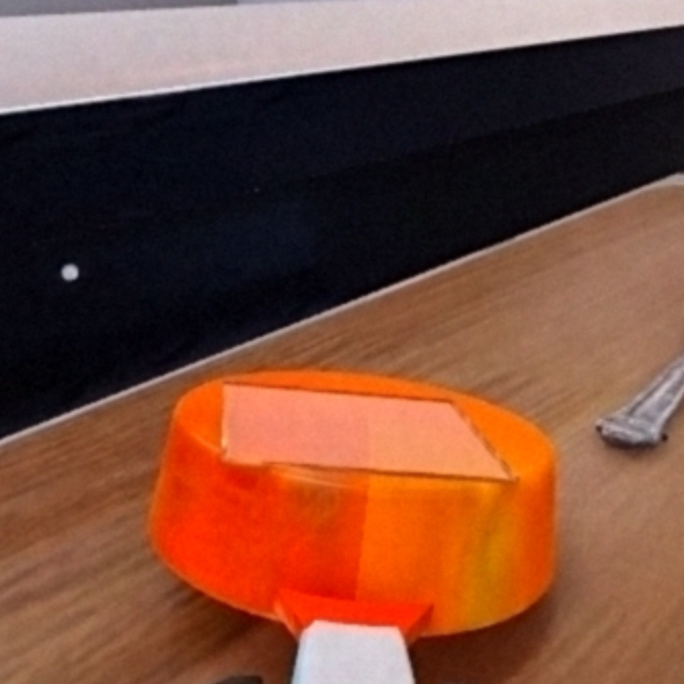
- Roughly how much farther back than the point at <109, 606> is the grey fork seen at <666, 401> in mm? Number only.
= 62
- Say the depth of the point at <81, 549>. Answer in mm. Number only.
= 214
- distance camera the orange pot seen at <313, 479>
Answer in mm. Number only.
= 146
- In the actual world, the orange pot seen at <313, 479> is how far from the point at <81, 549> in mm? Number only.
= 96
